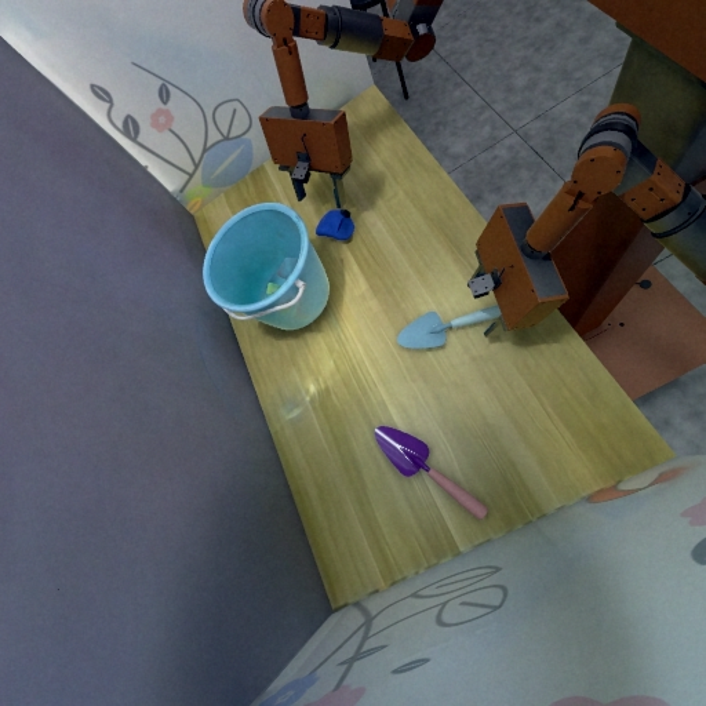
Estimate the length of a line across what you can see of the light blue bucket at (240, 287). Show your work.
True size ≈ 23.8 cm
Opposite edges: (237, 213), (286, 329)
Size in the image = √((286 − 237)² + (329 − 213)²) = 126 px
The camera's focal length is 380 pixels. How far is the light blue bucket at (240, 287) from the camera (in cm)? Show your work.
Distance from the camera = focal length × true size ÷ size in the image = 380 × 23.8 ÷ 126 = 71.8 cm
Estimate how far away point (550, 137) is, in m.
1.57
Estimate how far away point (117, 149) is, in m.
0.80
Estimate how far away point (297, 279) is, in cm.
64.7
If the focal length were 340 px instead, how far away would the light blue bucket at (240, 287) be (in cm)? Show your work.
Distance from the camera = focal length × true size ÷ size in the image = 340 × 23.8 ÷ 126 = 64.2 cm
